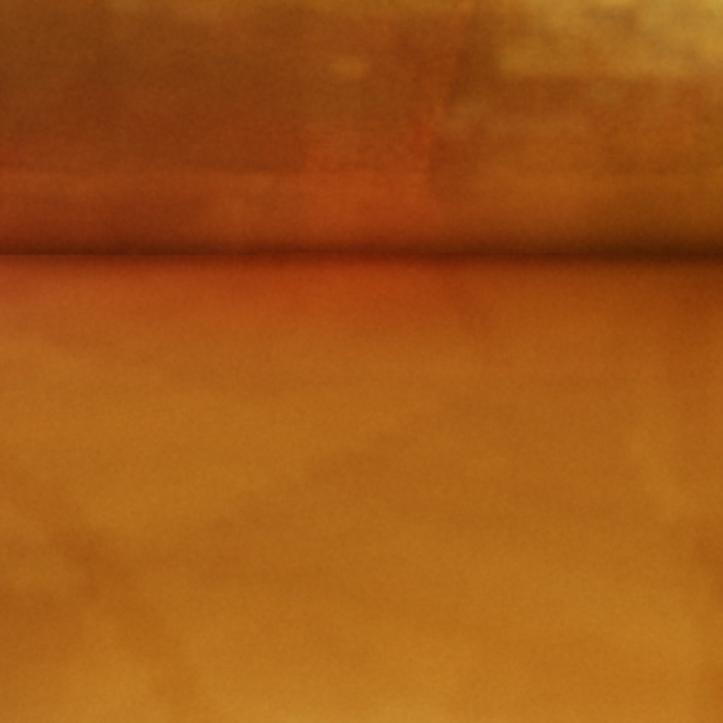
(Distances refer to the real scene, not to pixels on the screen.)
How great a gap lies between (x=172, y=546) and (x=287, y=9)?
76mm

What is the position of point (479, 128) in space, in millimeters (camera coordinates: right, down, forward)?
(17, -33, 210)

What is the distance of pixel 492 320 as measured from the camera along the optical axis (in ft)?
0.671

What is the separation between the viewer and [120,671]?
150mm

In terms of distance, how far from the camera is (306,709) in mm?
146

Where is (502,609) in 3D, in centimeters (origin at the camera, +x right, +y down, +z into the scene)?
(1.5, 2.5, 15.7)

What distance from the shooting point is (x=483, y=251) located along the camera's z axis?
220mm

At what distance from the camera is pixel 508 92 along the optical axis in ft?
0.678

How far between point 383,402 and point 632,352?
0.114 ft

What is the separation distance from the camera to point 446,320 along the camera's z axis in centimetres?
20.5

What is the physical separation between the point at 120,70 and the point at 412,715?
10.3 cm

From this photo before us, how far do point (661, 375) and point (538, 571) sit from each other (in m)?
0.042

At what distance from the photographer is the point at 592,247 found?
220mm

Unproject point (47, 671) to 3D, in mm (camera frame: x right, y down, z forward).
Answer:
(-30, 30, 150)

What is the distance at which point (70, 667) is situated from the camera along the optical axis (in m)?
0.151

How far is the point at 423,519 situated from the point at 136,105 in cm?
7.6

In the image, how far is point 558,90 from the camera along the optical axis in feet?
0.677
